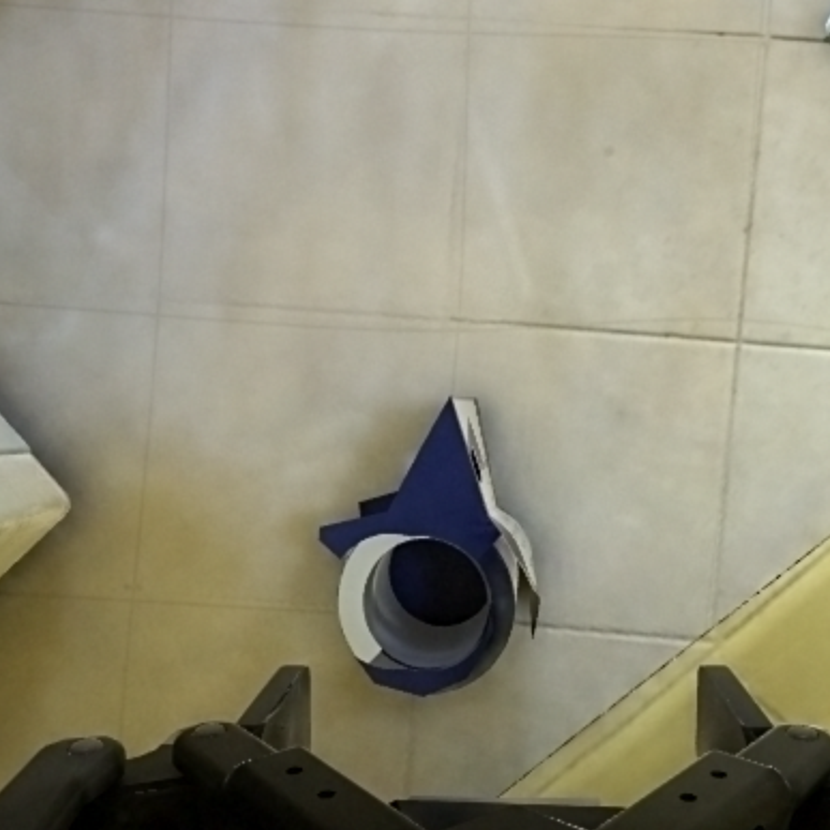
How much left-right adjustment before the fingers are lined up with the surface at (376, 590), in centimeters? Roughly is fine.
left 4 cm
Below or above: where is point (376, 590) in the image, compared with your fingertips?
above
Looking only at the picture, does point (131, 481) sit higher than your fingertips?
yes
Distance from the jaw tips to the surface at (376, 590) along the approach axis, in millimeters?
81 mm
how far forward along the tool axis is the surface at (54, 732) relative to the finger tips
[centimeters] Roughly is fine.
11 cm
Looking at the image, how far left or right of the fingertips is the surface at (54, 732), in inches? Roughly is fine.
left 7 in
